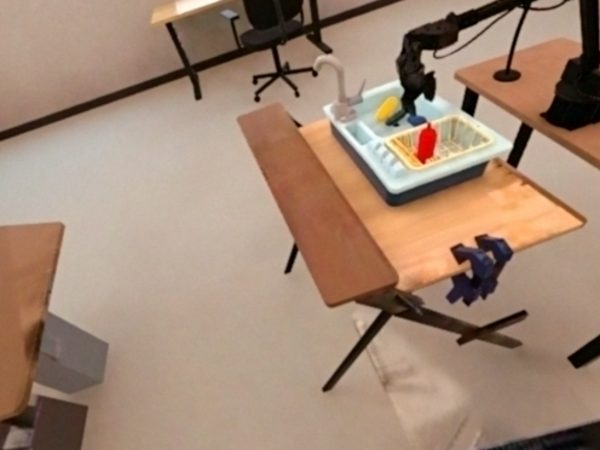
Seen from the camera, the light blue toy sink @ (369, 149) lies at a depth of six hundred ninety-three millimetres.
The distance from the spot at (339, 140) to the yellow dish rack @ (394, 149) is two hundred fifteen millimetres.
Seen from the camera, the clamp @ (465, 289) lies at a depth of six hundred twenty-two millimetres.
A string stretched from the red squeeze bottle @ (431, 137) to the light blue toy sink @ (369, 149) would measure one hundred thirty-six millimetres.
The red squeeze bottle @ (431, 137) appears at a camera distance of six hundred millimetres.
